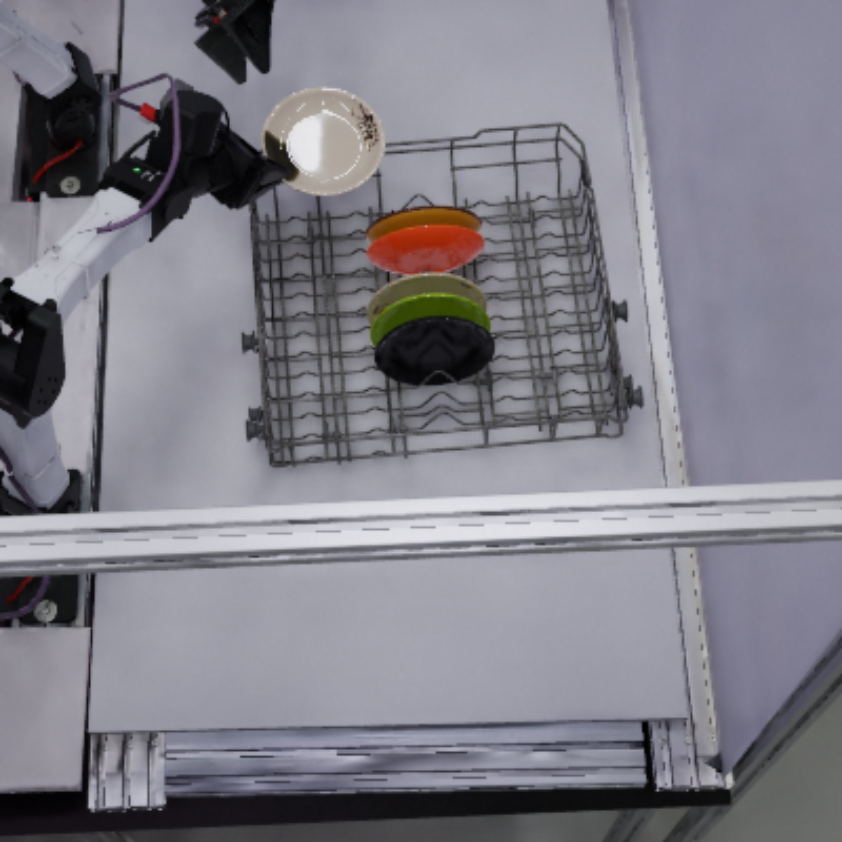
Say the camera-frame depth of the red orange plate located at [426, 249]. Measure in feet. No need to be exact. around 7 ft
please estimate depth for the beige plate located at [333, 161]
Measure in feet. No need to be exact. around 6 ft
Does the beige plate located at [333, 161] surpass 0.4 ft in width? yes
